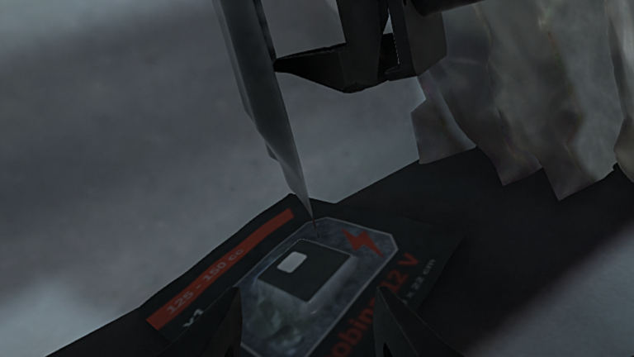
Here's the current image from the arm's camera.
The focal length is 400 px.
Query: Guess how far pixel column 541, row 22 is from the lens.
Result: That's 35.0cm.
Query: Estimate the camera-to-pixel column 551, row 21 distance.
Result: Roughly 35.2cm.
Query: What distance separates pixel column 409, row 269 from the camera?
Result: 32.0cm.
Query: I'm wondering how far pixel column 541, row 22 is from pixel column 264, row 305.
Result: It comes to 33.6cm.
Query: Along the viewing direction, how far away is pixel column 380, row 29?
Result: Estimated at 17.2cm.
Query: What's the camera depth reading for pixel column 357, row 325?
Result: Roughly 28.5cm from the viewpoint.
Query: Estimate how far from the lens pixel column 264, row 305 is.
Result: 31.9cm, roughly.
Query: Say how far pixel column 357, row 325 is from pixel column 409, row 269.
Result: About 6.5cm.
